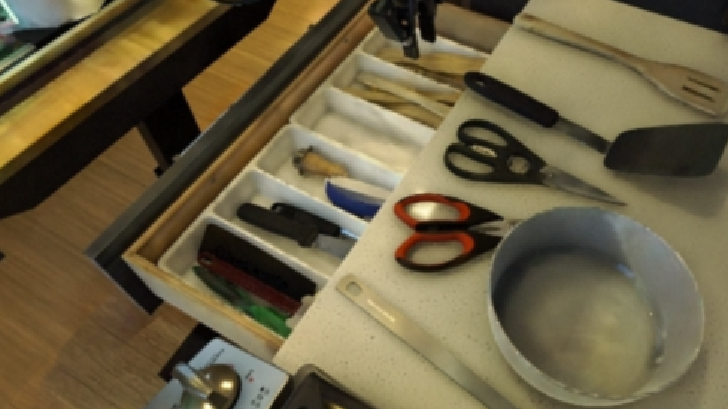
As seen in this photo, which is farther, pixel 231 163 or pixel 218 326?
pixel 231 163

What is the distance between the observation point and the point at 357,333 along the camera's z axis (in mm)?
499

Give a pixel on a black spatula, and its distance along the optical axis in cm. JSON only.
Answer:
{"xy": [654, 148], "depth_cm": 56.3}

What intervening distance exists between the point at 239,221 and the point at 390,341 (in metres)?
0.36

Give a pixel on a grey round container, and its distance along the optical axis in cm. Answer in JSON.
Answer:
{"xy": [624, 308], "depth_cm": 48.8}

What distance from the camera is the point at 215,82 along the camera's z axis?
206.5 cm

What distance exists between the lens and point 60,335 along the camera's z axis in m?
1.51

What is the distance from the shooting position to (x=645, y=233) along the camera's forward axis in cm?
46.8

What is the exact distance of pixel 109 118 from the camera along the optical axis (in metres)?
0.78

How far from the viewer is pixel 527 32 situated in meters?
0.73

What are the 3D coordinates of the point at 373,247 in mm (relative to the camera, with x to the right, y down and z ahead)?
(11, 44, 552)

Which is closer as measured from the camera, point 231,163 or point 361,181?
point 231,163

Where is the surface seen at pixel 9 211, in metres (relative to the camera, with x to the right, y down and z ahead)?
(-0.453, 0.010, 0.716)

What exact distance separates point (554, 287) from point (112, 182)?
1.66 meters

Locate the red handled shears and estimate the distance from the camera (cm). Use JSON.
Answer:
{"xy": [455, 230], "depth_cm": 53.9}

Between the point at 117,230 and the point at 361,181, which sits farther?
the point at 361,181

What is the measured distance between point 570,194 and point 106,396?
4.320 ft

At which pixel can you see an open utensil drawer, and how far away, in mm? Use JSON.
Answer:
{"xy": [154, 230], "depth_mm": 670}

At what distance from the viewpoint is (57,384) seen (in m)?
1.43

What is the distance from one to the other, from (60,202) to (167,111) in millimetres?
1118

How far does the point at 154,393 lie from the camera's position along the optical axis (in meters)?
1.40

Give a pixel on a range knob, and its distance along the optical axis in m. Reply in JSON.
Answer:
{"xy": [199, 402], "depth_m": 0.441}
